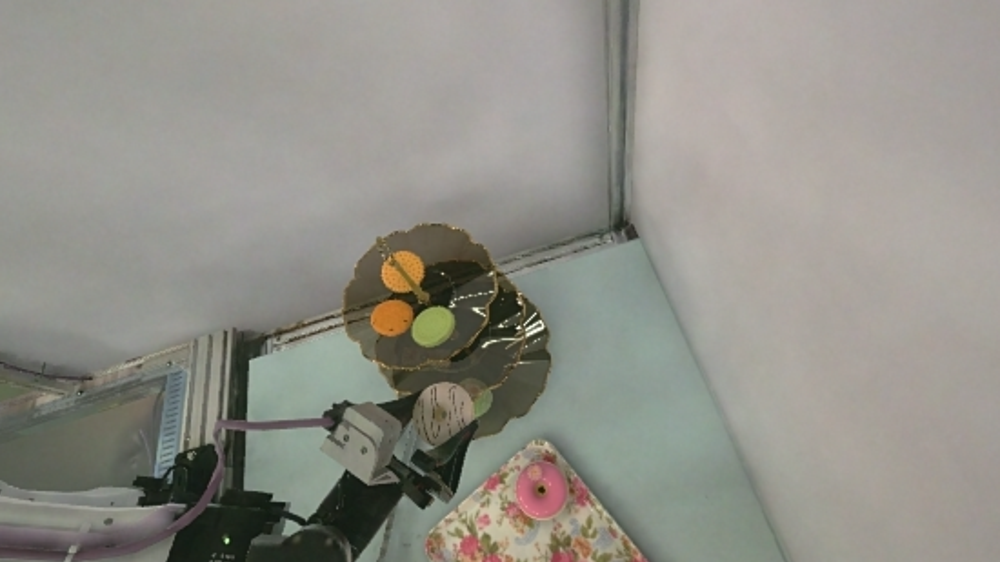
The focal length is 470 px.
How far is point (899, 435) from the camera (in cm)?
27.9
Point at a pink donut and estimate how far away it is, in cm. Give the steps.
Position in the image: (528, 479)
Edges: (514, 490), (568, 490)
Size in the image = 568 - 514 = 54 px
Physical size ~ 7.0 cm
Depth = focal length * physical size / size in the image = 470 * 7.0 / 54 = 60.9 cm
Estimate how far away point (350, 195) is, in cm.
63.8
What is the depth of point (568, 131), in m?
0.63
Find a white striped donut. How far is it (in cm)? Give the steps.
Position in the image: (453, 401)
Edges: (416, 431), (465, 392)
Size in the image = sqrt((465 - 416)**2 + (431 - 392)**2) = 63 px
Physical size ~ 6.7 cm
Depth = focal length * physical size / size in the image = 470 * 6.7 / 63 = 50.0 cm
